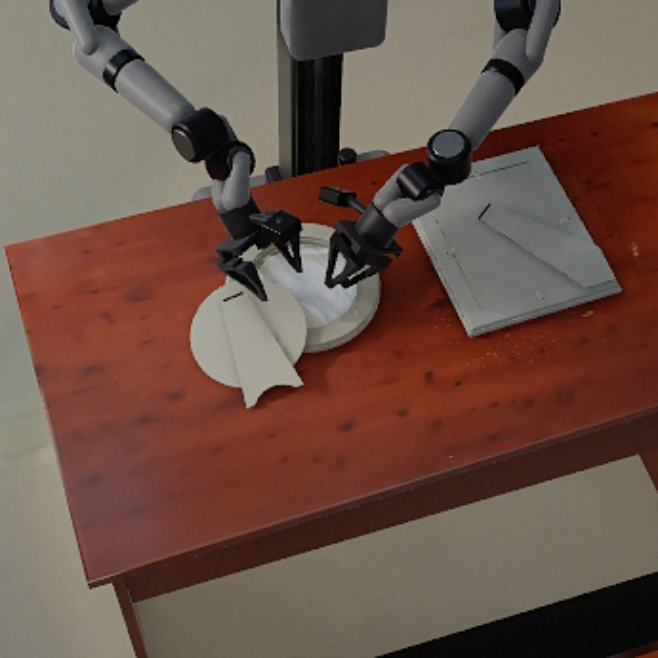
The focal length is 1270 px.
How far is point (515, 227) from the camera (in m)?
2.054
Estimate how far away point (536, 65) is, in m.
1.907
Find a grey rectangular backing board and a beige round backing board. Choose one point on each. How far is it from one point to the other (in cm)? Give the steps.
Grey rectangular backing board: at (515, 208), depth ≈ 208.3 cm
Beige round backing board: at (250, 361), depth ≈ 187.8 cm
Offset in the image plane ≈ 47.3 cm
Depth offset = 208.3 - 187.8 = 20.5 cm
Distance = √(offset in the image plane² + depth offset²) = √(47.3² + 20.5²) = 51.6 cm
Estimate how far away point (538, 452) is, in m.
2.108
